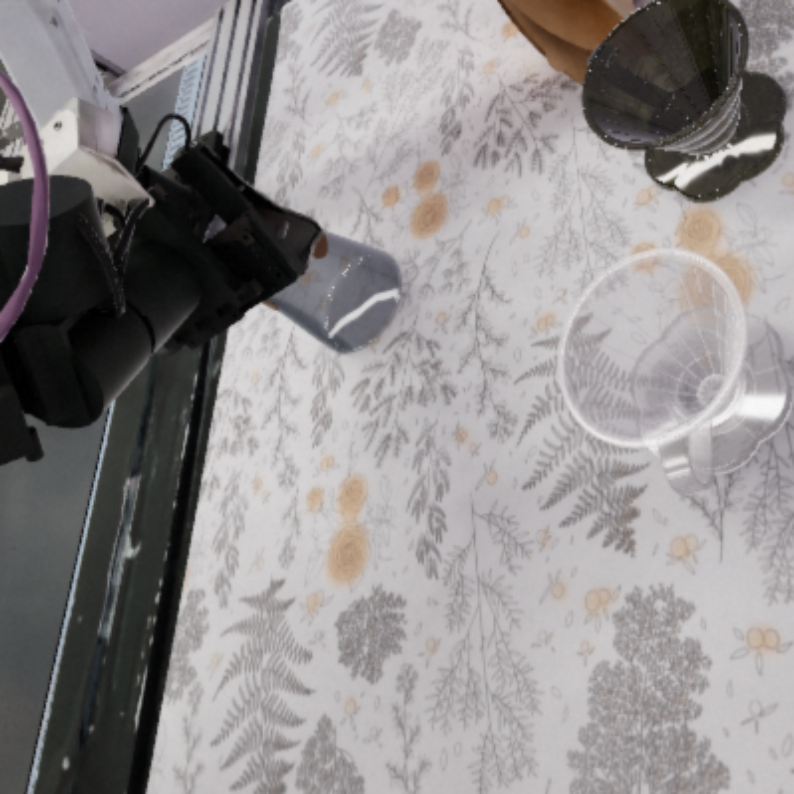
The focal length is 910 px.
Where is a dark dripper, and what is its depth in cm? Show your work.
Position in the image: (683, 86)
Opposite edges: (633, 13), (733, 191)
Apparent size = √((733 − 633)² + (191 − 13)²) = 204 px
Real size ≈ 12.5 cm
Distance = focal length × real size ÷ apparent size = 910 × 12.5 ÷ 204 = 55.8 cm
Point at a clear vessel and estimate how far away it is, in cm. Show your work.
Position in the image: (681, 335)
Opposite edges: (589, 284), (756, 451)
Apparent size = √((756 − 589)² + (451 − 284)²) = 236 px
Real size ≈ 12.5 cm
Distance = focal length × real size ÷ apparent size = 910 × 12.5 ÷ 236 = 48.2 cm
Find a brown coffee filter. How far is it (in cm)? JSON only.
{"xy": [582, 12], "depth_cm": 68.0}
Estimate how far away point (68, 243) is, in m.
0.429
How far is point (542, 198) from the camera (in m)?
0.664
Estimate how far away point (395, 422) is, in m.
0.662
